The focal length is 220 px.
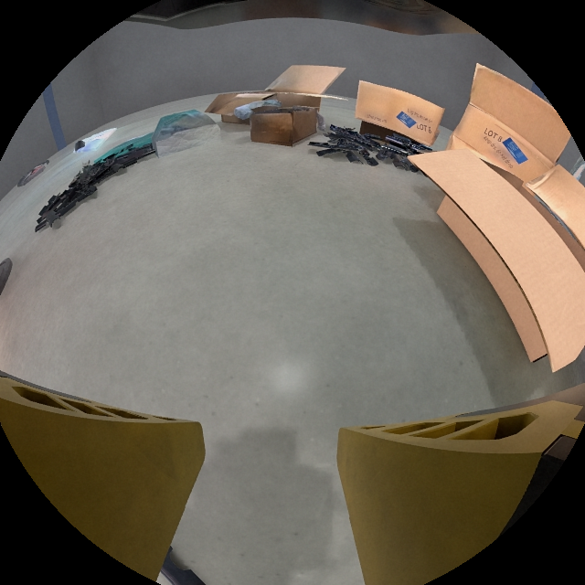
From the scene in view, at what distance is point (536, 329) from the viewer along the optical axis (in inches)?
6.47

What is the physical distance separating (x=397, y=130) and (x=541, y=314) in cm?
67.4

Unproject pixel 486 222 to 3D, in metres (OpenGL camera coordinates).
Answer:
(0.204, 0.073, -0.160)

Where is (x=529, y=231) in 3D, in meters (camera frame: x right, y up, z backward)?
(0.267, 0.068, -0.137)

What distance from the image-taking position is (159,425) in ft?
0.121

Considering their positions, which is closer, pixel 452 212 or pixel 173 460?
pixel 173 460

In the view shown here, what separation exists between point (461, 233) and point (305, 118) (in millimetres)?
508

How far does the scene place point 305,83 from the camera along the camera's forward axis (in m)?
0.627

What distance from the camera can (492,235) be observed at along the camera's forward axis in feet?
0.500

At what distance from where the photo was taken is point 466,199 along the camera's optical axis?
0.179 metres

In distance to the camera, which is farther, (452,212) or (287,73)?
(287,73)

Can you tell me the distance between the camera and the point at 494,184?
0.593ft

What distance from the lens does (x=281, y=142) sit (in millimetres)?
486

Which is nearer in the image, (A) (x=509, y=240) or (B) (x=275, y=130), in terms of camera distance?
(A) (x=509, y=240)

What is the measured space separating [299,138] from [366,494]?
674 millimetres

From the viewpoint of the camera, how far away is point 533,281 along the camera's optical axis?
0.386 ft

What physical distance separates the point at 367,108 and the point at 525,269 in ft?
2.235
